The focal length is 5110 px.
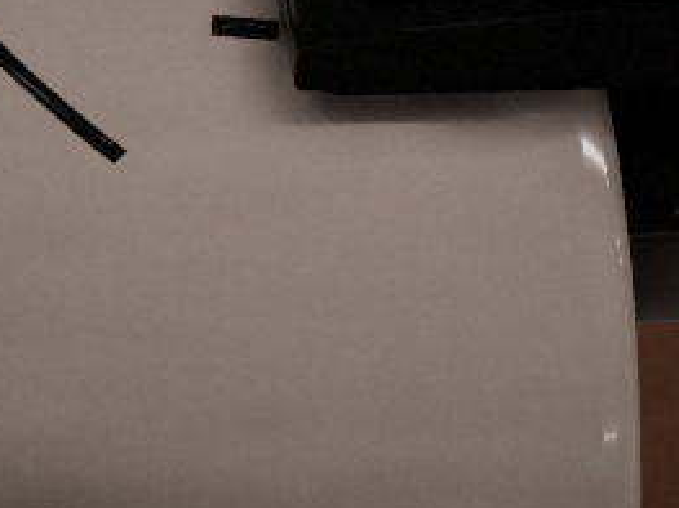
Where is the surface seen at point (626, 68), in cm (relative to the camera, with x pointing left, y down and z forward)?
(-2.5, -1.6, 45.4)

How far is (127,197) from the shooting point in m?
0.445

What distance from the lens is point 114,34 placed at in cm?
45.8

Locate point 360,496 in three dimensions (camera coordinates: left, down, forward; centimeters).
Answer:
(-0.2, 2.1, 44.2)

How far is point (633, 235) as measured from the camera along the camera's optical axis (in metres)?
0.466

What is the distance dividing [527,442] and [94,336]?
3.9 cm

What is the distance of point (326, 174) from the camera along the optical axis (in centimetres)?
44.8

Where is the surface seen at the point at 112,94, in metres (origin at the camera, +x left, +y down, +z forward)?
(0.020, -0.014, 0.451)

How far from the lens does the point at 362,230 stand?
17.54 inches

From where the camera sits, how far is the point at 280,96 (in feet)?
1.485

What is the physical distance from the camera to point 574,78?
1.488ft

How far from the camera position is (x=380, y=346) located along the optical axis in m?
0.442

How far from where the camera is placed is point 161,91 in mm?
452
